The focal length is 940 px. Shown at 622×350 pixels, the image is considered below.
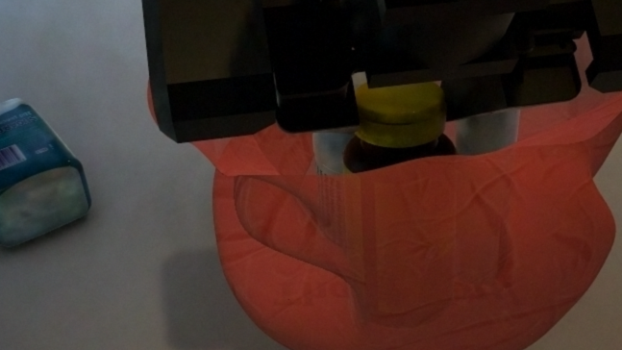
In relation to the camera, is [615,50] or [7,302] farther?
[7,302]

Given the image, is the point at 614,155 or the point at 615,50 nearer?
the point at 615,50

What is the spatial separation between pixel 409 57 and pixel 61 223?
30.2cm

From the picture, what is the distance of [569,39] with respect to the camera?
33.6 cm

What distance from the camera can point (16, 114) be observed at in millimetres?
565

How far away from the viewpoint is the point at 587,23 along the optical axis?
318 mm

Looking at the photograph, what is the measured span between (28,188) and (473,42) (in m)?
0.306

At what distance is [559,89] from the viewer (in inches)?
13.23

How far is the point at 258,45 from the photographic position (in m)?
0.302

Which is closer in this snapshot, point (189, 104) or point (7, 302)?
point (189, 104)

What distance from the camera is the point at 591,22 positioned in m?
0.315

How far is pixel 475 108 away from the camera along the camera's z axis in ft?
1.188

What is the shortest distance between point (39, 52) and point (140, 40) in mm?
77

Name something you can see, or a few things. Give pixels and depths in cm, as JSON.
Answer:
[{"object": "teal packet", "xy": [49, 179], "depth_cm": 51.6}]

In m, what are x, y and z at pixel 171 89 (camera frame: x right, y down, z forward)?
(-0.044, -0.027, 0.297)

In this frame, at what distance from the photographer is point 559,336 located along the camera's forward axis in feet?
1.469

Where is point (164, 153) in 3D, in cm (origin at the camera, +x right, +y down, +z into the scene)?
(-9.3, -1.4, 59.9)
